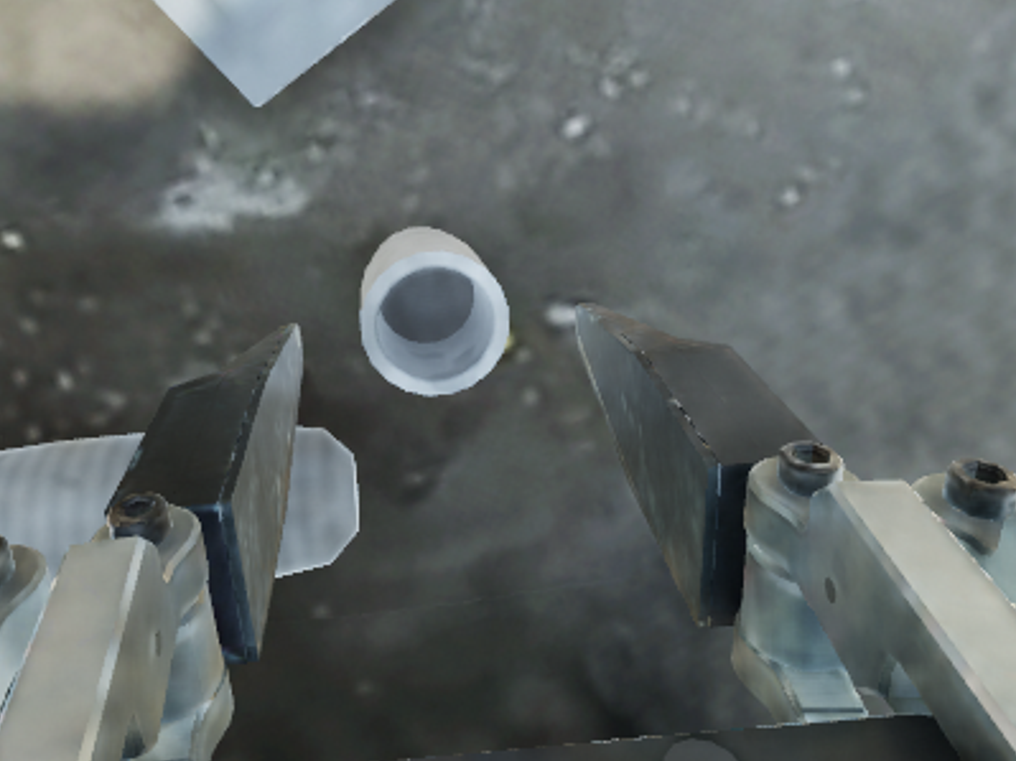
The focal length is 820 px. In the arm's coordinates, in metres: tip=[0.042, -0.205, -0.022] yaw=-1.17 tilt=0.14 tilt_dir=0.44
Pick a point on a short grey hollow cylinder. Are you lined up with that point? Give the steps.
Short grey hollow cylinder: pixel (423, 286)
Where the gripper would land: (431, 290)
Error right in the picture: about -0.002 m
Error up in the picture: about 0.001 m
Picture right, in the arm's axes = (cos(yaw), sin(yaw)) = (cos(-1.17), sin(-1.17)) = (0.390, -0.921)
Picture up, in the arm's axes = (-sin(yaw), cos(yaw)) = (0.921, 0.390)
Move = error right * picture right + error up * picture up = -0.002 * (0.390, -0.921) + 0.001 * (0.921, 0.390) = (0.000, 0.002) m
Target = tip + move = (0.042, -0.205) + (0.000, 0.002) = (0.042, -0.203) m
Length of the move = sqrt(0.000^2 + 0.002^2) = 0.002 m
Lined up (within 0.02 m)? 0.002 < 0.02, so yes
